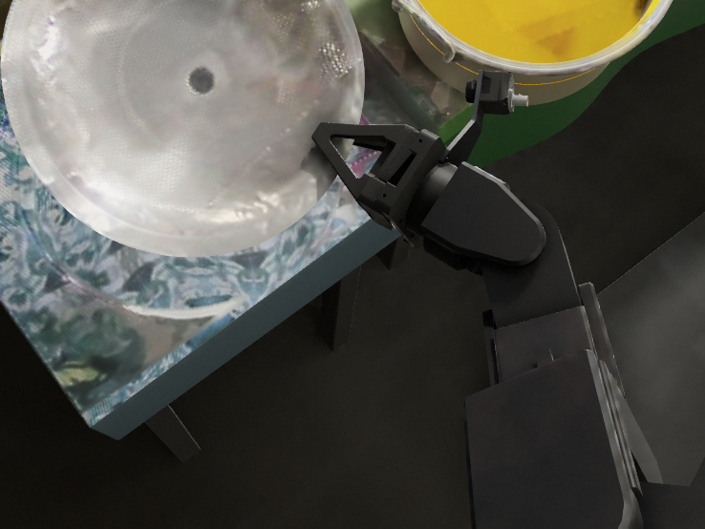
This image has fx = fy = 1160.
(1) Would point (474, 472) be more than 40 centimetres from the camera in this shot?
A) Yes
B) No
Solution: A) Yes
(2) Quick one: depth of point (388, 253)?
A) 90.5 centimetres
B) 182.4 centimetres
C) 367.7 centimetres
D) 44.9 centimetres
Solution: B) 182.4 centimetres
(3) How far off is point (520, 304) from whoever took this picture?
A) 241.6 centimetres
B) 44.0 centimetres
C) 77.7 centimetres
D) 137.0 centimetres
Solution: C) 77.7 centimetres
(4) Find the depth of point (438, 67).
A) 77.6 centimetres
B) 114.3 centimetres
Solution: B) 114.3 centimetres
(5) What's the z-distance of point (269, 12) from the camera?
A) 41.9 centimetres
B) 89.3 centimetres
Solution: B) 89.3 centimetres
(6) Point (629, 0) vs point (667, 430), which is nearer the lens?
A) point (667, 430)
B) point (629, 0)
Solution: B) point (629, 0)
